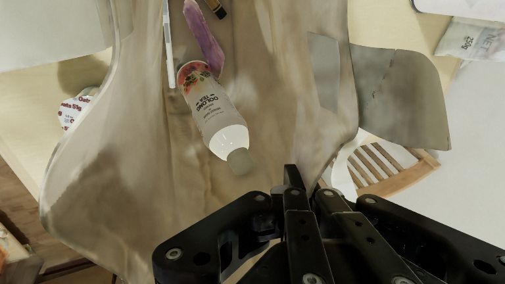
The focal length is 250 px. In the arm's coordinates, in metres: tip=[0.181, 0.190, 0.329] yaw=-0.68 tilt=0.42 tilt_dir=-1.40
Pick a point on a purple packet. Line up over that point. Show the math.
Purple packet: at (216, 64)
Going straight down, the gripper lands at: (218, 65)
Error right in the picture ≈ -0.003 m
Error up in the picture ≈ 0.002 m
Picture right, in the arm's axes = (cos(yaw), sin(yaw)) = (cos(-0.68), sin(-0.68)) = (0.778, -0.629)
Picture up, in the arm's axes = (-sin(yaw), cos(yaw)) = (0.629, 0.778)
Move = error right * picture right + error up * picture up = -0.003 * (0.778, -0.629) + 0.002 * (0.629, 0.778) = (-0.001, 0.003) m
New position = tip + move = (0.181, 0.190) + (-0.001, 0.003) = (0.180, 0.193) m
Distance to move = sqrt((-0.001)^2 + 0.003^2) = 0.003 m
Lined up before moving (within 0.02 m)? 0.003 < 0.02, so yes
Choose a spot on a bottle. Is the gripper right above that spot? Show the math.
Bottle: at (196, 87)
Going straight down, the gripper lands at: (218, 65)
Error right in the picture ≈ -0.039 m
Error up in the picture ≈ -0.023 m
Picture right, in the arm's axes = (cos(yaw), sin(yaw)) = (cos(-0.68), sin(-0.68)) = (0.778, -0.629)
Picture up, in the arm's axes = (-sin(yaw), cos(yaw)) = (0.629, 0.778)
Move = error right * picture right + error up * picture up = -0.039 * (0.778, -0.629) + (-0.023) * (0.629, 0.778) = (-0.045, 0.007) m
New position = tip + move = (0.181, 0.190) + (-0.045, 0.007) = (0.136, 0.197) m
Distance to move = sqrt((-0.045)^2 + 0.007^2) = 0.046 m
Lined up (within 0.02 m)? 0.046 >= 0.02, so no
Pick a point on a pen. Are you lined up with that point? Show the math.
Pen: at (168, 39)
Going straight down, the gripper lands at: (218, 65)
Error right in the picture ≈ -0.071 m
Error up in the picture ≈ 0.032 m
Picture right, in the arm's axes = (cos(yaw), sin(yaw)) = (cos(-0.68), sin(-0.68)) = (0.778, -0.629)
Picture up, in the arm's axes = (-sin(yaw), cos(yaw)) = (0.629, 0.778)
Move = error right * picture right + error up * picture up = -0.071 * (0.778, -0.629) + 0.032 * (0.629, 0.778) = (-0.035, 0.070) m
New position = tip + move = (0.181, 0.190) + (-0.035, 0.070) = (0.146, 0.260) m
Distance to move = sqrt((-0.035)^2 + 0.070^2) = 0.078 m
Lined up (within 0.02 m)? 0.078 >= 0.02, so no
